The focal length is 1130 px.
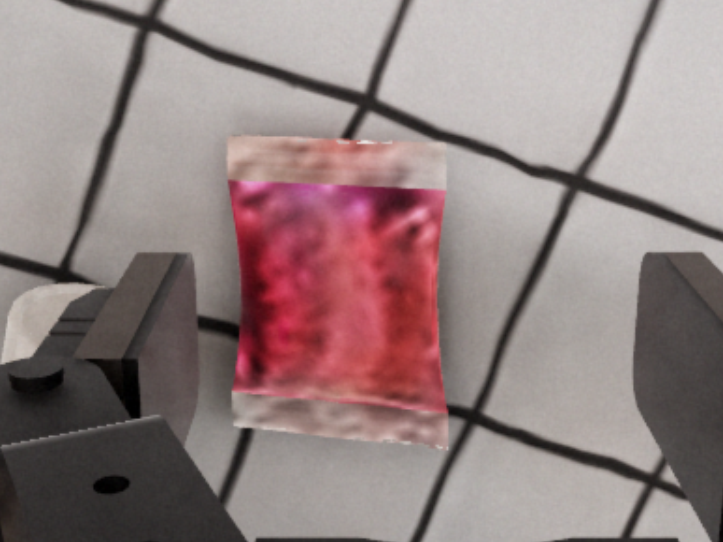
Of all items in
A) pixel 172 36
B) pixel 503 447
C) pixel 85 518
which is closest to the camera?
pixel 85 518

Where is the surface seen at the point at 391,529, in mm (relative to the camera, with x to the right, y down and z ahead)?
(6, 48, 213)

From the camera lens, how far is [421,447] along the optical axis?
20.8cm

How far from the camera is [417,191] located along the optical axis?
187 millimetres

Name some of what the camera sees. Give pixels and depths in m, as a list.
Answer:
- red wrapped candy (312,223): 0.183 m

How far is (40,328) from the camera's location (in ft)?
0.56

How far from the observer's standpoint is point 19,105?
18.7 centimetres

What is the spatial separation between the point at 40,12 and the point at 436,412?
0.10 m

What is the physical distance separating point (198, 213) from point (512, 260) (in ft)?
0.18

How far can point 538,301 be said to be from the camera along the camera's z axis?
199 millimetres

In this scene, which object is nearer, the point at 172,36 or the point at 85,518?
the point at 85,518

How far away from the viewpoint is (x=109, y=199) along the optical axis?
192 millimetres

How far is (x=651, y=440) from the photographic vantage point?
0.687 ft

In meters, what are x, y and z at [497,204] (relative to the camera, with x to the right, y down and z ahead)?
(0.023, -0.011, 0.192)

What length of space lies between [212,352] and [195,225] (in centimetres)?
2.4

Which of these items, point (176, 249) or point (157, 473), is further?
point (176, 249)

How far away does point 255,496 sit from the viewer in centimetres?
21.0
